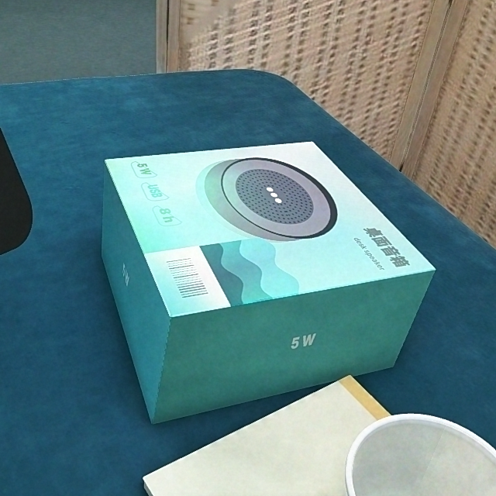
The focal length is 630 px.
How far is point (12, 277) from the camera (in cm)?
44.7
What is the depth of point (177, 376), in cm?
34.5
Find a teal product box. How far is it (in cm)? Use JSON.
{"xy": [274, 312], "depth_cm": 34.5}
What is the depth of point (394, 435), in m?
0.278
